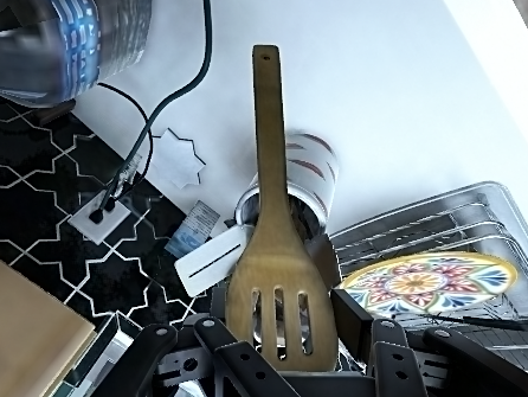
Input: How far does the arm still need to advance before the fingertips are even with the metal dish rack seen at x=515, y=243?
Output: Looking down the gripper's axis, the fingertips are behind the metal dish rack seen at x=515, y=243 by 191 millimeters.
Input: To center the gripper on the white turner seen at x=191, y=260, go left or right?
Output: With the gripper as reference, the white turner seen at x=191, y=260 sits to the left.
Input: With depth held fixed, what translation aligns the gripper with the large plastic water bottle seen at x=45, y=46?
Output: Aligning the claw with the large plastic water bottle seen at x=45, y=46 in the gripper's frame takes 233 millimeters to the left and 210 millimeters up.
Input: Operator question: is the metal dish rack seen at x=515, y=243 to the gripper's left in this view? (Y/N)
Output: N
Input: How far forward until the jaws are level with the white turner seen at x=191, y=260?
Output: Measured along the approach axis, the fingertips are short of the white turner seen at x=191, y=260 by 286 millimeters.
